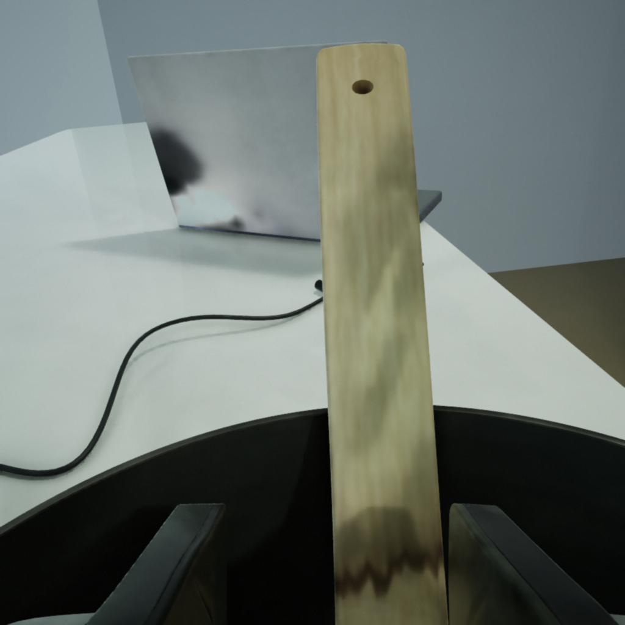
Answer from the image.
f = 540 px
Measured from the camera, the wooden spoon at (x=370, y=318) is 11.4 centimetres away.
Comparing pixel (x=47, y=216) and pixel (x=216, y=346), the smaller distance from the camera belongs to pixel (x=216, y=346).
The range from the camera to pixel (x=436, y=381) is 36.6 centimetres.
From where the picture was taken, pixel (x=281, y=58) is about 51.9 centimetres away.
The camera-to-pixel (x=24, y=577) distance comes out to 9.3 centimetres.
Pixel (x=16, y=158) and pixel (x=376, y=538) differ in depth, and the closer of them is pixel (x=376, y=538).
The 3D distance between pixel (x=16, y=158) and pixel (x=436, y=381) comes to 131.8 centimetres.
